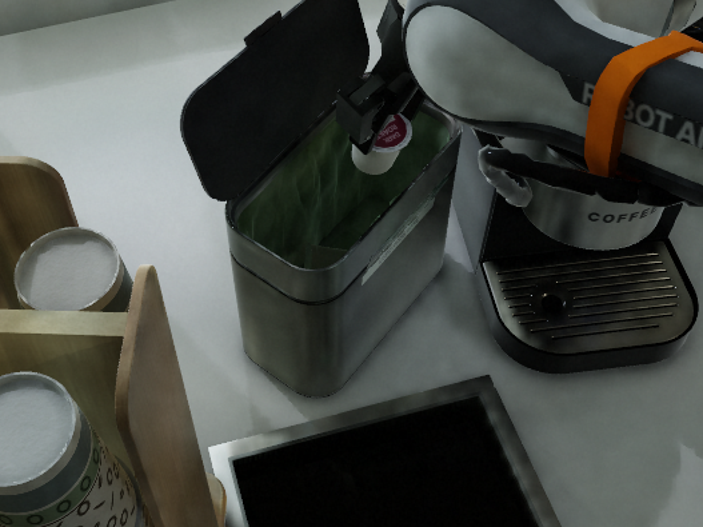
Along the camera's viewing axis, the coffeemaker drip tray located at <583, 315> is thirty-nine inches out.
Along the camera's viewing axis, the spot at <168, 331> is twenty-one inches out.
Along the camera's viewing axis, the spot at <143, 103> is forty-seven inches out.
Along the camera's viewing axis, the spot at <688, 451> is thirty-seven inches out.
Along the camera's viewing axis, the spot at <403, 420> is thirty-eight inches out.
Along the camera's viewing axis, the spot at <179, 88> is forty-eight inches out.
